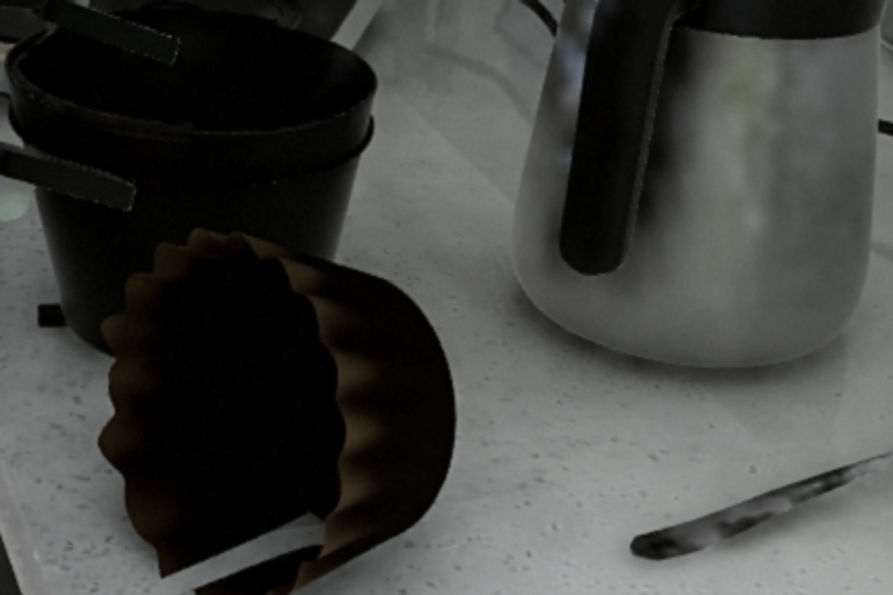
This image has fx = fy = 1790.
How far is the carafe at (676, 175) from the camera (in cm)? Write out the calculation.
Real span ≈ 14.5 cm
Opposite edges: (523, 166), (873, 188)
Span in pixels = √((873 - 523)² + (188 - 166)²) = 351 px
Distance = focal length · real span / span in pixels = 1790 · 14.5 / 351 = 73.9 cm
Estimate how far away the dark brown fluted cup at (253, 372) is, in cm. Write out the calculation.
Real span ≈ 11.4 cm
Opposite edges: (185, 246), (354, 559)
Span in pixels = √((354 - 185)² + (559 - 246)²) = 356 px
Distance = focal length · real span / span in pixels = 1790 · 11.4 / 356 = 57.3 cm
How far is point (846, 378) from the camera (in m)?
0.754
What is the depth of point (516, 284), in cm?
79.6
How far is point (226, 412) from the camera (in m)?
0.614
